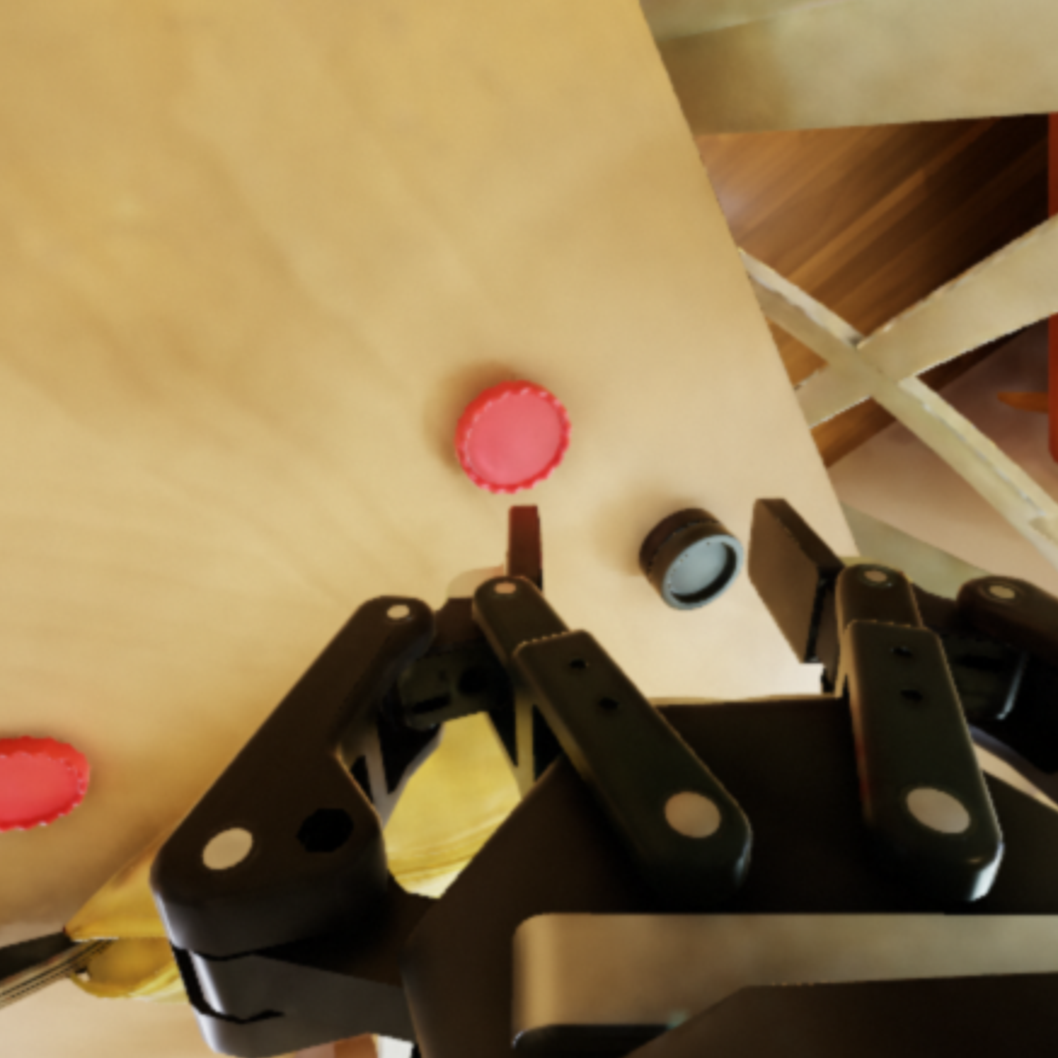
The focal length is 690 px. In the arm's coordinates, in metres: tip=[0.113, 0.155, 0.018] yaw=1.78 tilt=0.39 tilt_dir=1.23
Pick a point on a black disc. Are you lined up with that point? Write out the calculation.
Black disc: at (708, 548)
Where the gripper would land: (577, 456)
Offset right in the image ≈ 0.042 m
Offset up in the image ≈ -0.039 m
Image right, in the arm's axes = (cos(yaw), sin(yaw)) = (cos(1.78), sin(1.78)) = (-0.208, 0.978)
Image up, in the arm's axes = (-sin(yaw), cos(yaw)) = (-0.978, -0.208)
Move = offset right · image right + offset up · image up = 0.042 · (-0.208, 0.978) + (-0.039) · (-0.978, -0.208) = (0.029, 0.049) m
Target = tip + move = (0.113, 0.155) + (0.029, 0.049) = (0.142, 0.204) m
Length of the move = √(0.029² + 0.049²) = 0.057 m
Lined up (within 0.02 m)? 0.057 ≥ 0.02, so no
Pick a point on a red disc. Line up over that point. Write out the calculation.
Red disc: at (519, 432)
Where the gripper would land: (577, 456)
Offset right in the image ≈ -0.019 m
Offset up in the image ≈ 0.014 m
Image right, in the arm's axes = (cos(yaw), sin(yaw)) = (cos(1.78), sin(1.78)) = (-0.208, 0.978)
Image up, in the arm's axes = (-sin(yaw), cos(yaw)) = (-0.978, -0.208)
Move = offset right · image right + offset up · image up = -0.019 · (-0.208, 0.978) + 0.014 · (-0.978, -0.208) = (-0.010, -0.021) m
Target = tip + move = (0.113, 0.155) + (-0.010, -0.021) = (0.103, 0.134) m
Length of the move = √((-0.010)² + (-0.021)²) = 0.023 m
Lined up before the move (within 0.02 m)? 0.023 ≥ 0.02, so no
